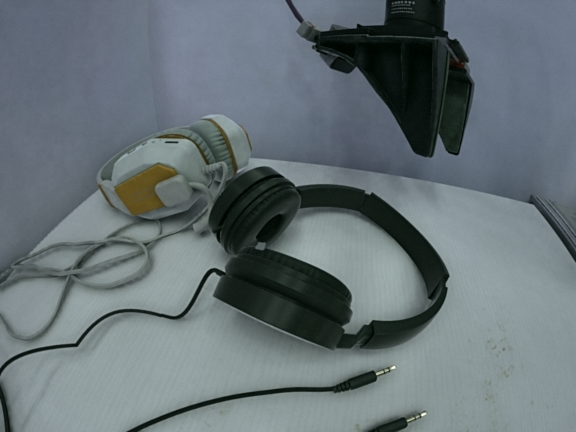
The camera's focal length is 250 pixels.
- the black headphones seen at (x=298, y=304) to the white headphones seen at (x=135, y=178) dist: 18.5 centimeters
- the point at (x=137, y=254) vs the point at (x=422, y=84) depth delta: 6.6 centimeters
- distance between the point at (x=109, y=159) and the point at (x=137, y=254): 22.7 centimeters
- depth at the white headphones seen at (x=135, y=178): 19.8 centimeters
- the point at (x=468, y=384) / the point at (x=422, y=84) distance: 20.4 centimeters
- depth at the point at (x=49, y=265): 18.2 centimeters
